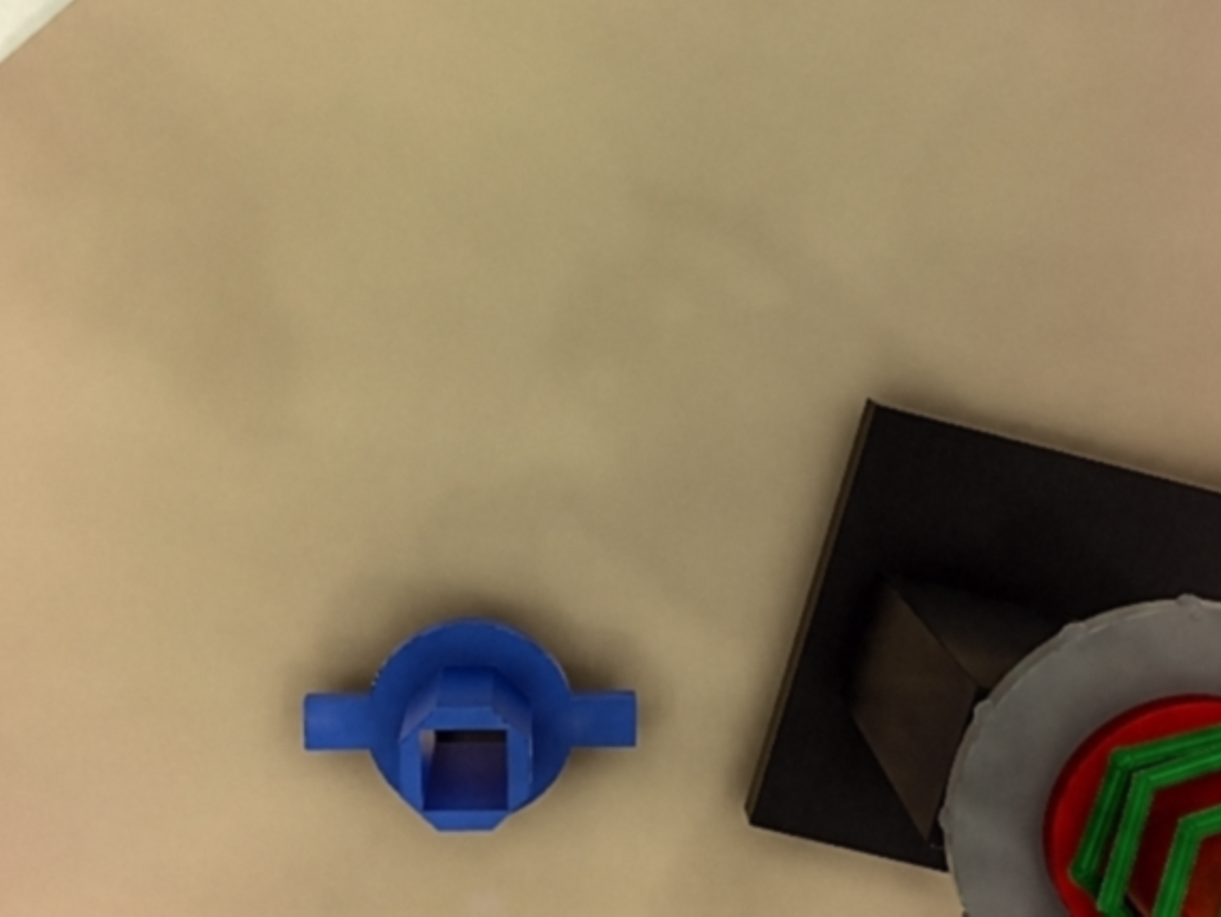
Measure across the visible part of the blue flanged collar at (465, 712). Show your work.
True size ≈ 3.7 cm
Edges: (419, 630), (520, 808)
Apparent size = sqrt((520 - 419)^2 + (808 - 630)^2) = 205 px
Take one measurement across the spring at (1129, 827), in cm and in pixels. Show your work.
True size ≈ 2.6 cm
Edges: (1089, 894), (1188, 732)
Apparent size = sqrt((1188 - 1089)^2 + (894 - 732)^2) = 190 px
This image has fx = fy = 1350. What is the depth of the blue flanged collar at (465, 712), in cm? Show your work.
Depth = focal length * true size / apparent size = 1350 * 3.7 / 205 = 24.4 cm
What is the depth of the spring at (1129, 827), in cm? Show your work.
Depth = focal length * true size / apparent size = 1350 * 2.6 / 190 = 18.5 cm
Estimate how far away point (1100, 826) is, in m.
0.182
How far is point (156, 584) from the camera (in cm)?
25.6
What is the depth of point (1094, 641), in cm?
18.5
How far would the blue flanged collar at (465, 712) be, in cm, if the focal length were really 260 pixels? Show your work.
Depth = focal length * true size / apparent size = 260 * 3.7 / 205 = 4.7 cm
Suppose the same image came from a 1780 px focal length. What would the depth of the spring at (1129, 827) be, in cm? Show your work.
Depth = focal length * true size / apparent size = 1780 * 2.6 / 190 = 24.4 cm
